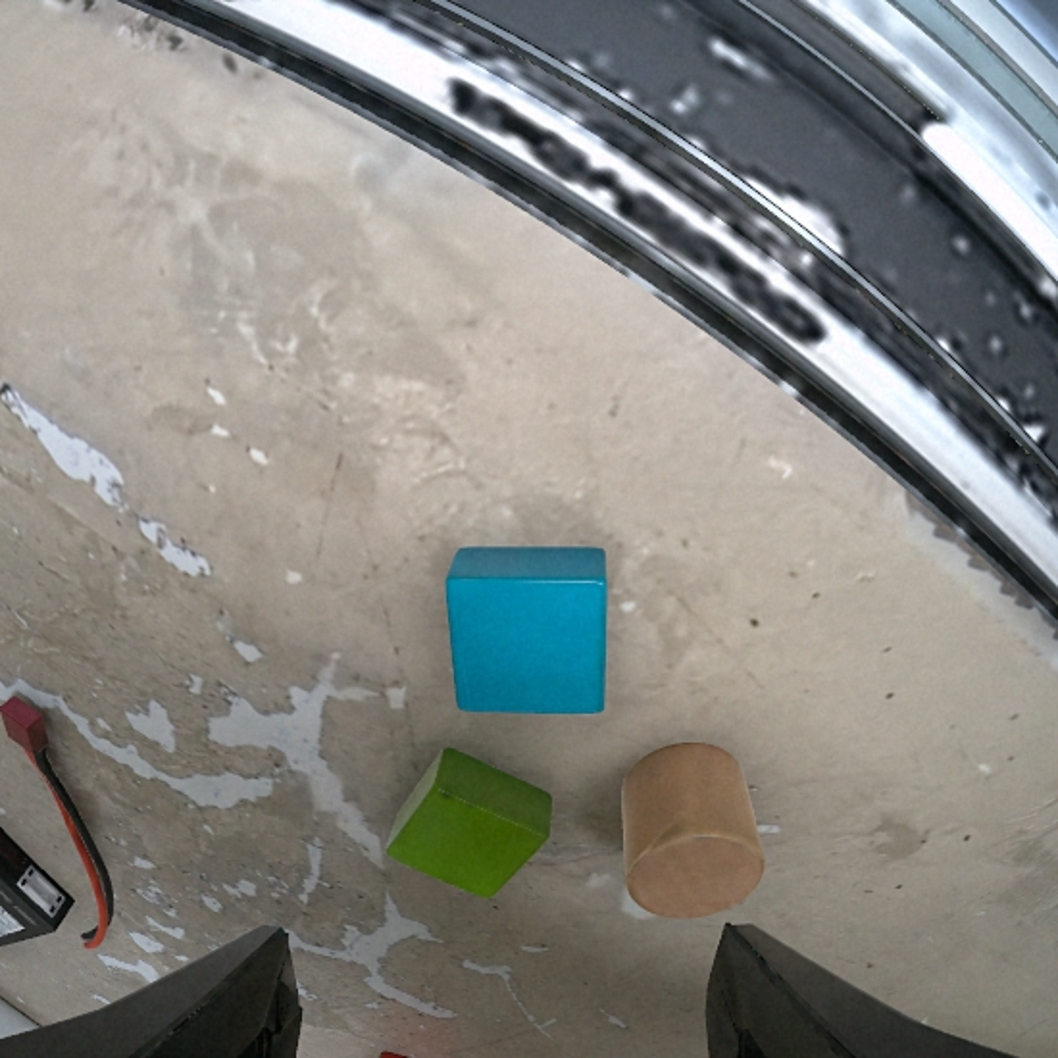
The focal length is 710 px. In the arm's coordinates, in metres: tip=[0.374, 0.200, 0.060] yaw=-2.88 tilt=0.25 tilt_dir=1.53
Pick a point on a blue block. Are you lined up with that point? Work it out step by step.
Blue block: pixel (537, 666)
Where the gripper would land: (537, 680)
Gap right in the image ≈ 0.000 m
Gap up in the image ≈ 0.003 m
Image right, in the arm's axes = (cos(yaw), sin(yaw)) = (cos(-2.88), sin(-2.88)) = (-0.966, -0.259)
Image up, in the arm's axes = (-sin(yaw), cos(yaw)) = (0.259, -0.966)
Move = gap right * image right + gap up * image up = 0.000 * (-0.966, -0.259) + 0.003 * (0.259, -0.966) = (0.001, -0.003) m
Goal = tip + move = (0.374, 0.200) + (0.001, -0.003) = (0.375, 0.197) m
Length of the move = sqrt(0.001^2 + (-0.003)^2) = 0.003 m
Lined up (within 0.02 m)? 0.003 < 0.02, so yes
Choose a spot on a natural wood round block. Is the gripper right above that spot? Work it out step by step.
Natural wood round block: pixel (693, 831)
Where the gripper would land: (537, 680)
Gap right in the image ≈ 0.031 m
Gap up in the image ≈ -0.026 m
Image right, in the arm's axes = (cos(yaw), sin(yaw)) = (cos(-2.88), sin(-2.88)) = (-0.966, -0.259)
Image up, in the arm's axes = (-sin(yaw), cos(yaw)) = (0.259, -0.966)
Move = gap right * image right + gap up * image up = 0.031 * (-0.966, -0.259) + (-0.026) * (0.259, -0.966) = (-0.037, 0.017) m
Goal = tip + move = (0.374, 0.200) + (-0.037, 0.017) = (0.337, 0.217) m
Length of the move = sqrt((-0.037)^2 + 0.017^2) = 0.041 m
Lined up (within 0.02 m)? 0.041 >= 0.02, so no
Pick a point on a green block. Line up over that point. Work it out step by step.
Green block: pixel (479, 810)
Where the gripper would land: (537, 680)
Gap right in the image ≈ -0.012 m
Gap up in the image ≈ -0.035 m
Image right, in the arm's axes = (cos(yaw), sin(yaw)) = (cos(-2.88), sin(-2.88)) = (-0.966, -0.259)
Image up, in the arm's axes = (-sin(yaw), cos(yaw)) = (0.259, -0.966)
Move = gap right * image right + gap up * image up = -0.012 * (-0.966, -0.259) + (-0.035) * (0.259, -0.966) = (0.003, 0.037) m
Goal = tip + move = (0.374, 0.200) + (0.003, 0.037) = (0.377, 0.237) m
Length of the move = sqrt(0.003^2 + 0.037^2) = 0.037 m
Lined up before the move (within 0.02 m)? 0.037 >= 0.02, so no
